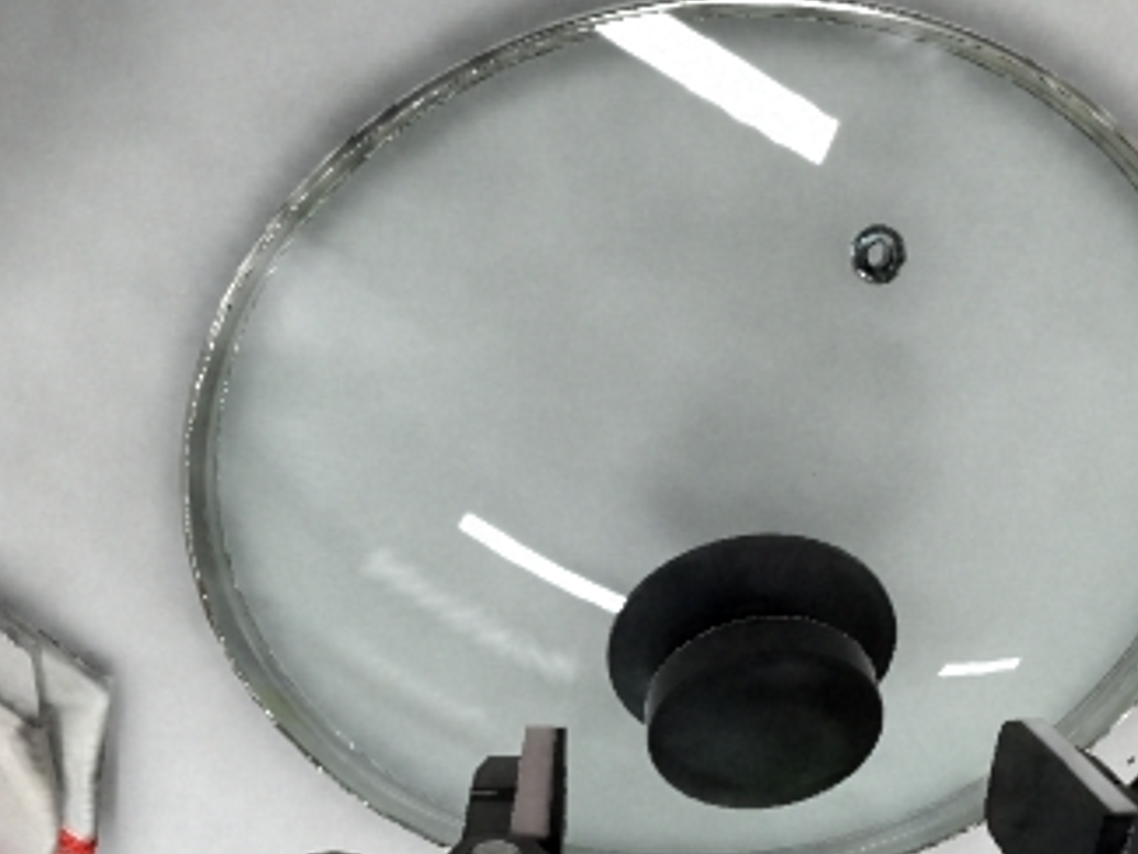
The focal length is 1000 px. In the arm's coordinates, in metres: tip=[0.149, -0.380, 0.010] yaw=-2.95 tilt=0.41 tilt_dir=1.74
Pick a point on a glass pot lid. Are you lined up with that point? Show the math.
Glass pot lid: at (635, 439)
Going straight down, the gripper lands at: (770, 722)
Gap right in the picture ~ -0.025 m
Gap up in the picture ~ 0.038 m
Picture right, in the arm's axes = (cos(yaw), sin(yaw)) = (cos(-2.95), sin(-2.95)) = (-0.982, -0.190)
Picture up, in the arm's axes = (-sin(yaw), cos(yaw)) = (0.190, -0.982)
Move = gap right * picture right + gap up * picture up = -0.025 * (-0.982, -0.190) + 0.038 * (0.190, -0.982) = (0.032, -0.033) m
Goal = tip + move = (0.149, -0.380) + (0.032, -0.033) = (0.181, -0.413) m
Distance to move = sqrt(0.032**2 + (-0.033)**2) = 0.046 m
Lined up (within 0.02 m)? 0.046 >= 0.02, so no
